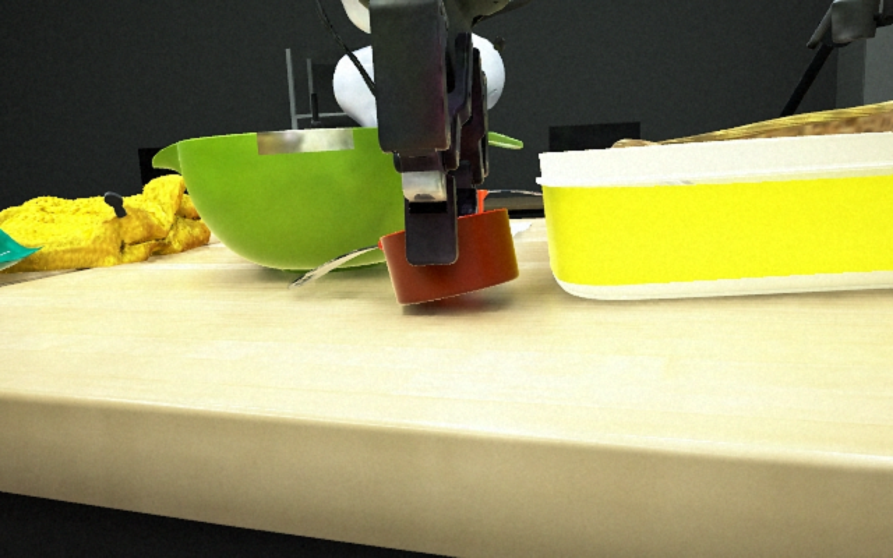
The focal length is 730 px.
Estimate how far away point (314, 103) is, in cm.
171.5
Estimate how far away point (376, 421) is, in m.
0.20
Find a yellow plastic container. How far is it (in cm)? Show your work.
Location: (655, 247)
Opposite edges: (713, 141), (720, 295)
Span in pixels = sqrt((720 - 713)^2 + (295 - 141)^2) = 154 px
Real span: about 6.8 cm
Depth = focal length * real span / span in pixels = 730 * 6.8 / 154 = 32.2 cm
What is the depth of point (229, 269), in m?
0.52
